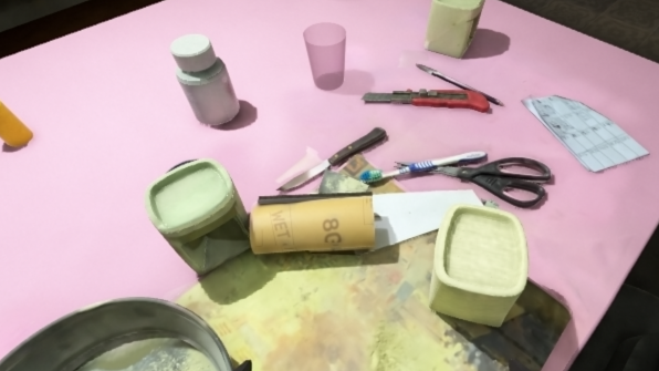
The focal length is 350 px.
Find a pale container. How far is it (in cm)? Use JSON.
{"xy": [470, 244], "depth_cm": 32.2}
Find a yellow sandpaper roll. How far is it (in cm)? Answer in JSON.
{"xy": [343, 228], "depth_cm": 37.3}
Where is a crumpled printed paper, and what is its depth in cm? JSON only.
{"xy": [588, 138], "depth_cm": 51.8}
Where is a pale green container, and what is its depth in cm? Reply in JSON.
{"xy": [452, 4], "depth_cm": 57.8}
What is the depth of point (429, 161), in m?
0.48
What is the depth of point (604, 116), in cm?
54.6
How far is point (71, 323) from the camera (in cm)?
32.1
